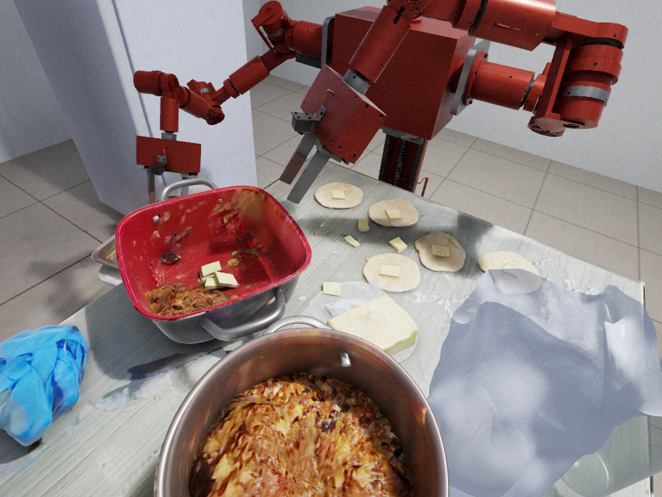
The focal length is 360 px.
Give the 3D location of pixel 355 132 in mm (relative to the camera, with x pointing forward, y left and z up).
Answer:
(452, -31, 146)

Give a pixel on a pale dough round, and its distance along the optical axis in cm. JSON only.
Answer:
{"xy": [376, 214], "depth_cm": 75.7}

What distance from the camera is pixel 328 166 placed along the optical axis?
901 mm

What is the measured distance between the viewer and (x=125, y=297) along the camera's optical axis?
0.565 metres

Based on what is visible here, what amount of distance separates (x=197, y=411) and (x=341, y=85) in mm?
420

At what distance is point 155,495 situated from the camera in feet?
0.890

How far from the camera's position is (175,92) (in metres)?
0.910

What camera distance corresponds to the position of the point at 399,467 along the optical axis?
0.367m

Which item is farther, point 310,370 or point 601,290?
point 601,290

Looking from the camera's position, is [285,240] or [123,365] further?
[285,240]

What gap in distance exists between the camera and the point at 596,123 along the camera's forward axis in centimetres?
48.5

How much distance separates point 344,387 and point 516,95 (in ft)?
2.377

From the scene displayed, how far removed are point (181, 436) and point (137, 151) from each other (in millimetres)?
835

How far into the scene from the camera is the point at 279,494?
1.085ft

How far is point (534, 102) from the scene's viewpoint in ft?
2.538

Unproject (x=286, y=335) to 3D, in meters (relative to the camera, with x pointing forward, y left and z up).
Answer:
(0.384, 0.047, -0.093)

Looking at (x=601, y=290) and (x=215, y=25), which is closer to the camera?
(x=601, y=290)

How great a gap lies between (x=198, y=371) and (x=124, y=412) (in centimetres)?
9.2
